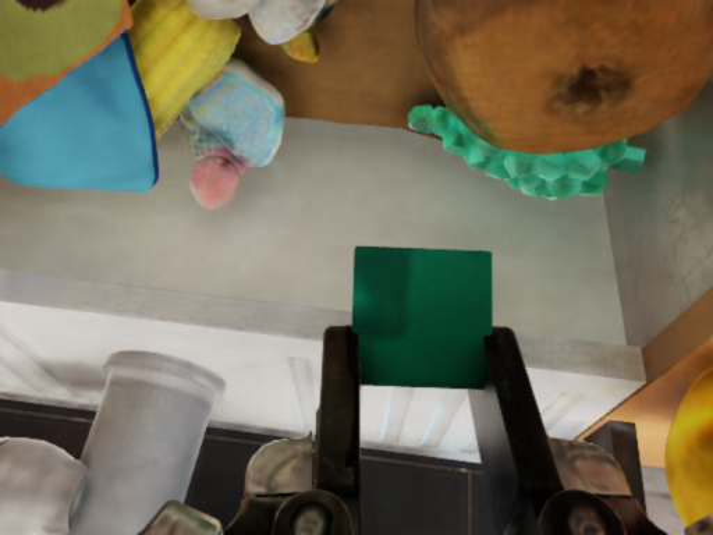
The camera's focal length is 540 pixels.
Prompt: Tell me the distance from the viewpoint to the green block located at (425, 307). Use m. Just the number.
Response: 0.112

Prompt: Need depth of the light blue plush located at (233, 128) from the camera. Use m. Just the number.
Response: 0.180

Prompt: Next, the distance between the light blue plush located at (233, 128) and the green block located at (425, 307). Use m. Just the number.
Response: 0.103

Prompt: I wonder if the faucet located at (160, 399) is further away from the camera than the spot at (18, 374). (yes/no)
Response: No

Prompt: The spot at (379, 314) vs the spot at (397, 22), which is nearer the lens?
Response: spot at (379, 314)

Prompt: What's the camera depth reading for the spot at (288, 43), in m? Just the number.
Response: 0.167

